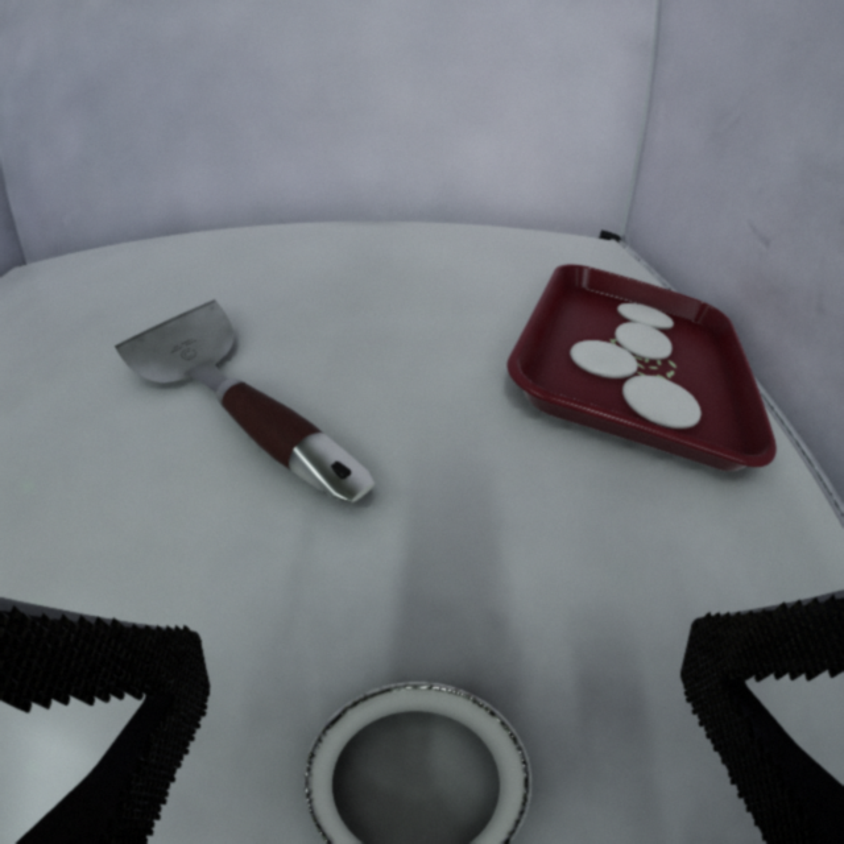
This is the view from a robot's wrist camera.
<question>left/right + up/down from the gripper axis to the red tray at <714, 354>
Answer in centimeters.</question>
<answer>24.9 centimeters to the right; 12.3 centimeters up</answer>
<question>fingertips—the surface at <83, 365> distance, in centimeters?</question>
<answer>37.4 centimeters</answer>
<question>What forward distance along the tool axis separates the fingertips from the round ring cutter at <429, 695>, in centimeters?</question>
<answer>4.6 centimeters</answer>
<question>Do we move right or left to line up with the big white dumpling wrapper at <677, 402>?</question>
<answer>Right</answer>
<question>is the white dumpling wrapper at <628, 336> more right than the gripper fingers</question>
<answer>Yes</answer>
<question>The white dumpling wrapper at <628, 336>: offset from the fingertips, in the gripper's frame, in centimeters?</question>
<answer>16.0 centimeters to the right; 13.2 centimeters up; 24.2 centimeters forward</answer>
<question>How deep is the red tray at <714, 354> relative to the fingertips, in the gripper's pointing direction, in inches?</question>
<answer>9.6 inches</answer>
